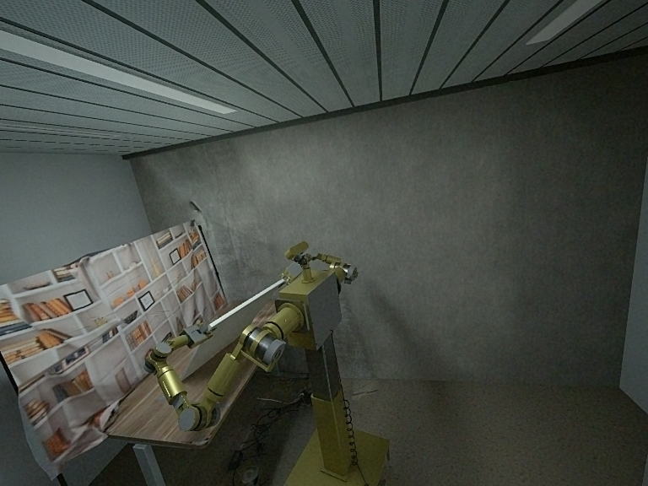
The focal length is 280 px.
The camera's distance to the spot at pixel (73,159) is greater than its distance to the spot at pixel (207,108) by 0.71 meters.
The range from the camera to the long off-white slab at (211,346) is 1.70 meters.
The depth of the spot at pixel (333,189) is 2.32 meters.
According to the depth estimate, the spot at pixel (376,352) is 2.65 meters from the camera.
